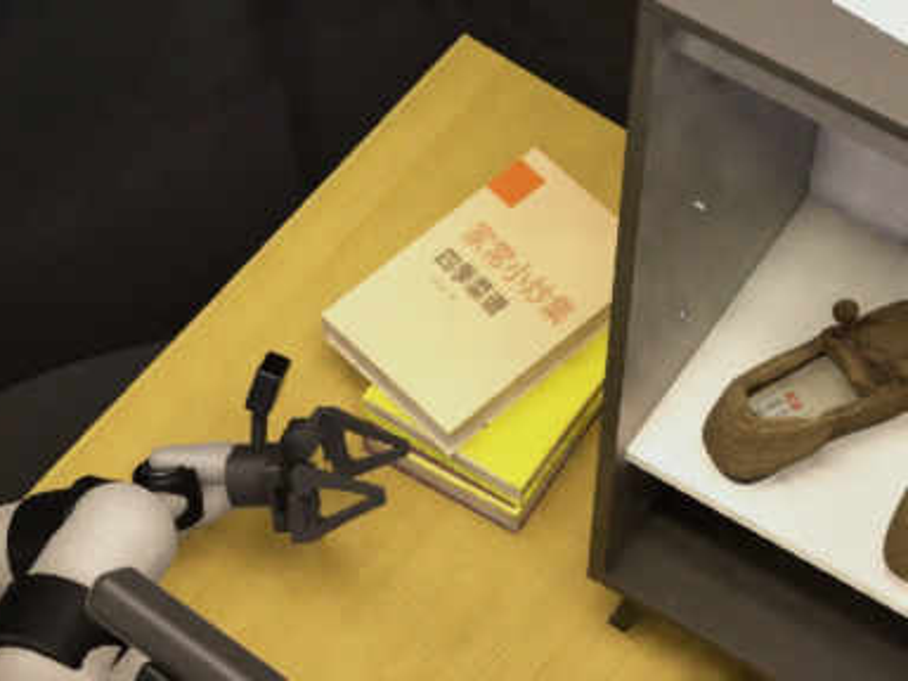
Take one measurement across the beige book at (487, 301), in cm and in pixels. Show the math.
Actual size ≈ 27.1 cm
Endpoints: (380, 389), (604, 208)
Size in pixels = √((604 − 380)² + (389 − 208)²) = 288 px
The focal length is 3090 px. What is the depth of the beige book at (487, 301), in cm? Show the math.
Depth = focal length × actual size ÷ size in pixels = 3090 × 27.1 ÷ 288 = 290.8 cm
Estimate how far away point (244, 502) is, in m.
2.668
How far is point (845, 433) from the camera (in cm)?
245.8
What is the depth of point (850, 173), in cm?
252.3
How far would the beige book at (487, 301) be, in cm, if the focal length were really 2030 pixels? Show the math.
Depth = focal length × actual size ÷ size in pixels = 2030 × 27.1 ÷ 288 = 191.0 cm
